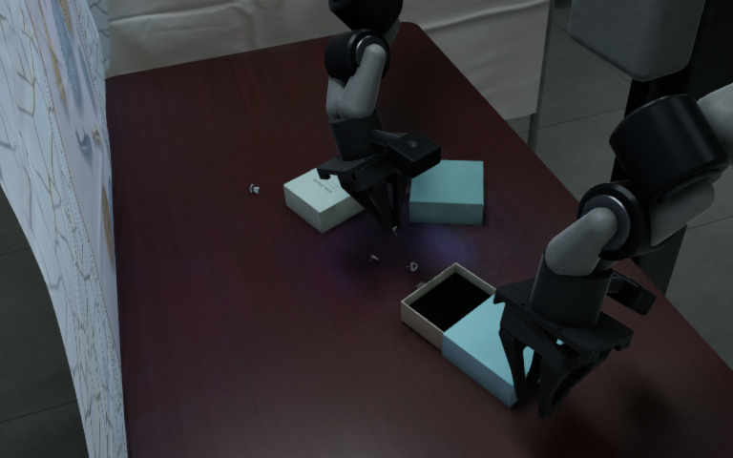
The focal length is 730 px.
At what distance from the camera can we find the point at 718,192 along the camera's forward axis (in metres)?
2.132

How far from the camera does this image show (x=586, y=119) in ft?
8.044

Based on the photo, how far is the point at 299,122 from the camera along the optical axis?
3.756ft

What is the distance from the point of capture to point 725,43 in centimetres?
104.5

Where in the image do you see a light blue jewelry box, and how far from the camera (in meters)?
(445, 196), 0.932 meters

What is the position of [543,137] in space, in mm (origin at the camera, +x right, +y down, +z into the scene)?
(575, -296, 2383)

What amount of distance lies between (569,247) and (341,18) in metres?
0.380

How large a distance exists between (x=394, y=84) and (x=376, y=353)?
57.3 cm

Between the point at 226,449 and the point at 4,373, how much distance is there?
127.0 cm

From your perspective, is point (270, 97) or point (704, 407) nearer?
point (704, 407)

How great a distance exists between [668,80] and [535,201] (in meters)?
0.301

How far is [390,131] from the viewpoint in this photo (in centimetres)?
111.5

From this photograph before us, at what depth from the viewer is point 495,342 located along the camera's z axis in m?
0.748

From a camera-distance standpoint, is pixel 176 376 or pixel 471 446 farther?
pixel 176 376

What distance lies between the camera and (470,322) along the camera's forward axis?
770 millimetres

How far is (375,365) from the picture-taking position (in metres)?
0.776

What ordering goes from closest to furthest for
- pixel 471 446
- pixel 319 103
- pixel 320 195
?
pixel 471 446
pixel 320 195
pixel 319 103

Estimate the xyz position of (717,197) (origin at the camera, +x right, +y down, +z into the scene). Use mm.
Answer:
(1010, -89, 2112)
